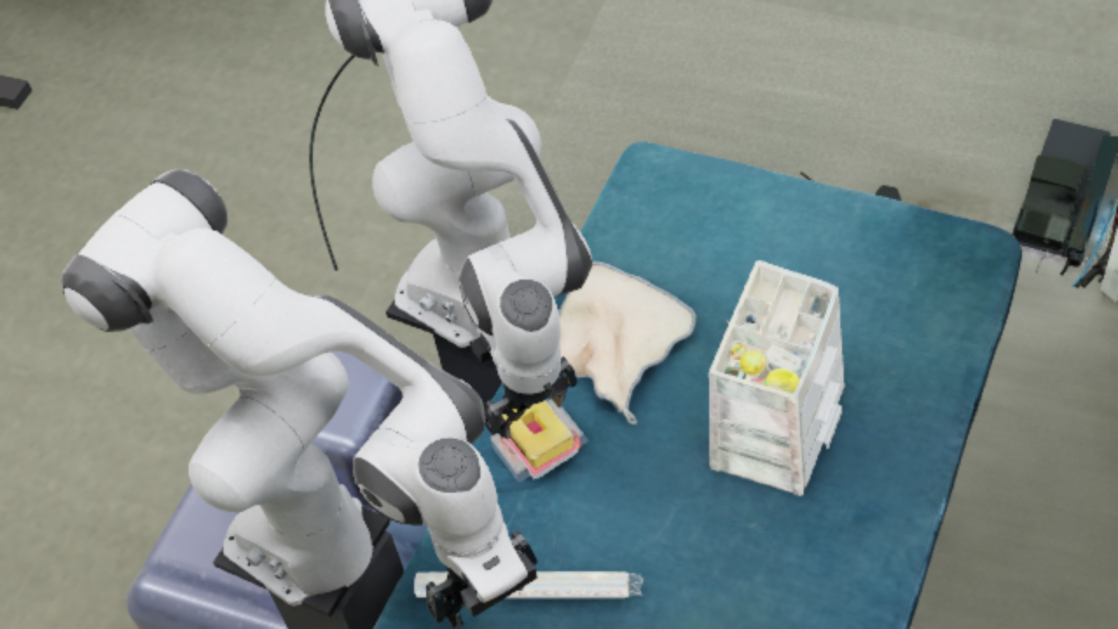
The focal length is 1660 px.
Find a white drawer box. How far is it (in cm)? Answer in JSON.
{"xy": [778, 455], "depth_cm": 236.3}
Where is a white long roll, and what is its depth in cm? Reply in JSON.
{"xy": [577, 589], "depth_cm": 233.3}
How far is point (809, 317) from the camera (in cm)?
231.3
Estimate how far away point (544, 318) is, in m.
2.150
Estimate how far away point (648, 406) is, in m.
2.545
